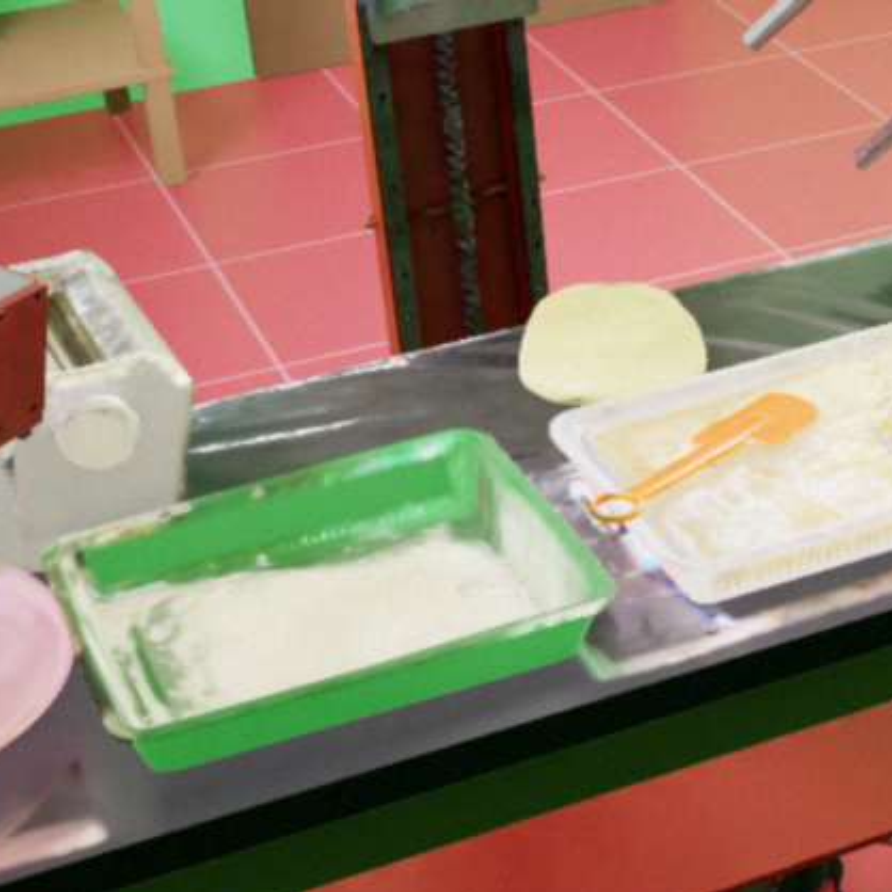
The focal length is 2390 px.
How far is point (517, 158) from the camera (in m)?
2.033
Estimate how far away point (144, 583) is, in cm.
129.7
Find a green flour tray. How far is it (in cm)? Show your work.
Location: (395, 624)
Endpoints: (79, 664), (569, 524)
Size in pixels = sqrt((569 - 79)^2 + (664 - 524)^2) = 510 px
Actual size ≈ 25.9 cm
Depth = focal length * actual size / size in pixels = 2390 * 25.9 / 510 = 121.4 cm
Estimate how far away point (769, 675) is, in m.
1.245
